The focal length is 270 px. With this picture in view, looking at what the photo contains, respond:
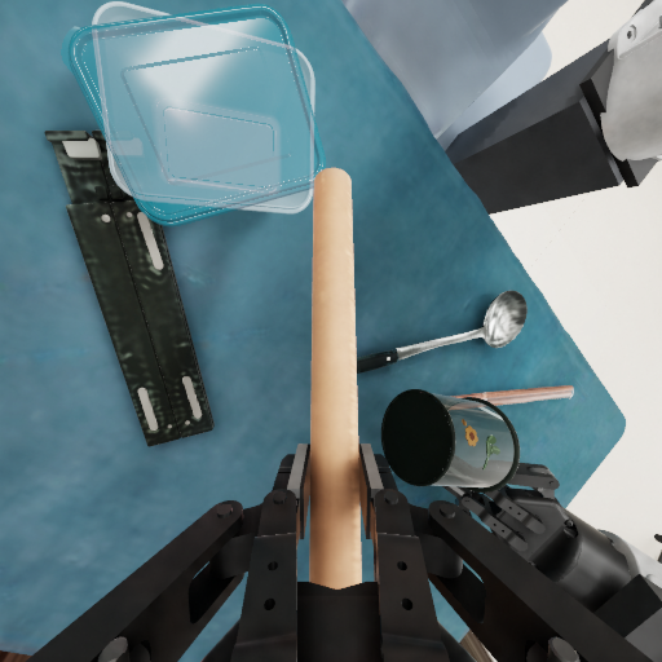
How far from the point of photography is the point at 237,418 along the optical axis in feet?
1.01

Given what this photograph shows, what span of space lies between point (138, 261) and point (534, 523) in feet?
1.46

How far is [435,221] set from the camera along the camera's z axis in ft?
1.06

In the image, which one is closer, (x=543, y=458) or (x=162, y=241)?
(x=162, y=241)

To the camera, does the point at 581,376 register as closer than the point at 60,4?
No

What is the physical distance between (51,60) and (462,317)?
1.493ft

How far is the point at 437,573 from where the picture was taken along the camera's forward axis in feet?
0.30

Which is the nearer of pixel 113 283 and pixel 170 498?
pixel 113 283

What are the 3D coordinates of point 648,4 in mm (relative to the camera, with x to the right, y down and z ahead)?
(383, -394, 331)

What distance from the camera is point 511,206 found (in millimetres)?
553

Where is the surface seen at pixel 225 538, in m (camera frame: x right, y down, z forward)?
(-0.034, 0.066, 0.088)

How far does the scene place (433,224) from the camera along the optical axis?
32.4 cm

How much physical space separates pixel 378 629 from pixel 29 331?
12.97 inches

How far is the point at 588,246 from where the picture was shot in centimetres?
131.7

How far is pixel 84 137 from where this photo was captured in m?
0.21

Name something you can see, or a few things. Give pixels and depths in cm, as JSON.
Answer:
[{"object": "silver ladle", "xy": [511, 305], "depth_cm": 36.5}, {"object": "long black slab", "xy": [141, 286], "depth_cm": 24.1}, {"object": "wooden rolling pin", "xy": [332, 270], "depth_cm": 14.9}, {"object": "teal lid", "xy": [246, 97], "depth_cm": 19.2}, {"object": "brown chopsticks", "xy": [520, 396], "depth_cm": 41.5}, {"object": "black pen holder", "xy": [432, 453], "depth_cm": 23.4}]

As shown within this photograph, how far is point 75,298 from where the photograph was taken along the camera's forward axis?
24.1cm

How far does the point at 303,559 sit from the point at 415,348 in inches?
12.83
